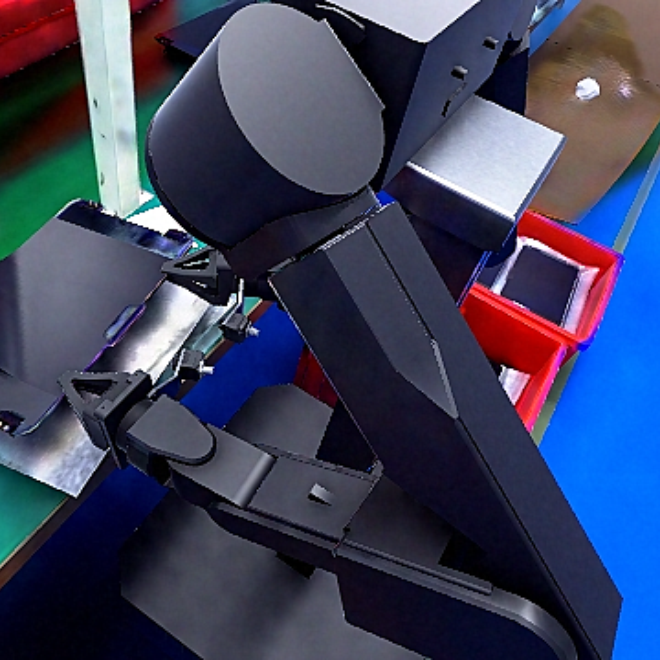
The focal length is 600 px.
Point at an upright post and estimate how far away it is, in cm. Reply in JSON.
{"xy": [114, 180], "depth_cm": 91.5}
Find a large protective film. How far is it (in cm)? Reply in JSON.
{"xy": [50, 327], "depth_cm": 68.9}
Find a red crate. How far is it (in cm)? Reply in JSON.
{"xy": [600, 297], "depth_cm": 179.1}
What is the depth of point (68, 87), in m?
1.174
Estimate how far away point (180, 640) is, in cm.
110.7
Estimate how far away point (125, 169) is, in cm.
91.1
